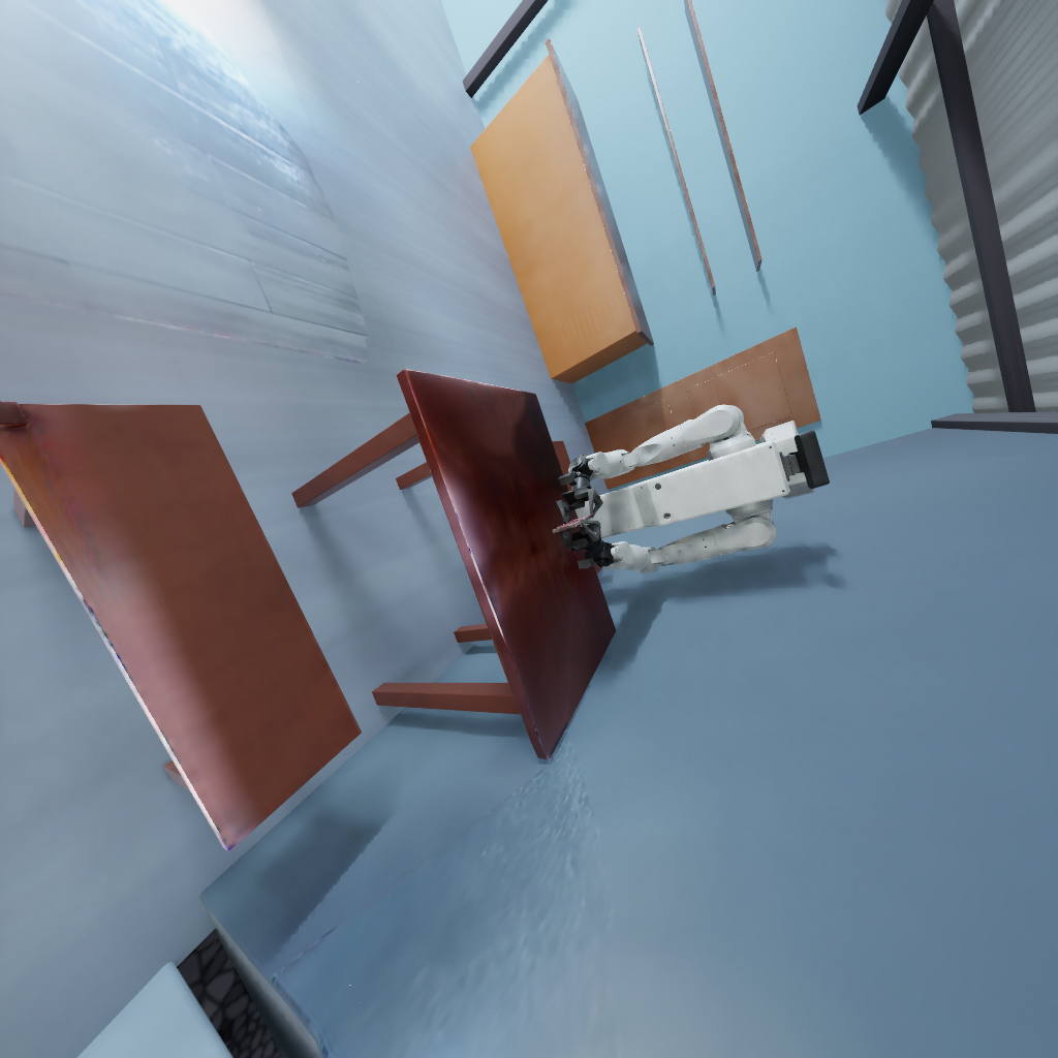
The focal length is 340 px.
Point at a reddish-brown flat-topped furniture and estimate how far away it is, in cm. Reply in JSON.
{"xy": [253, 659], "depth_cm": 69.8}
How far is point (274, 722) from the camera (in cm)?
70.1
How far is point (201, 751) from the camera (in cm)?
61.0
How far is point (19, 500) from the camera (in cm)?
70.5
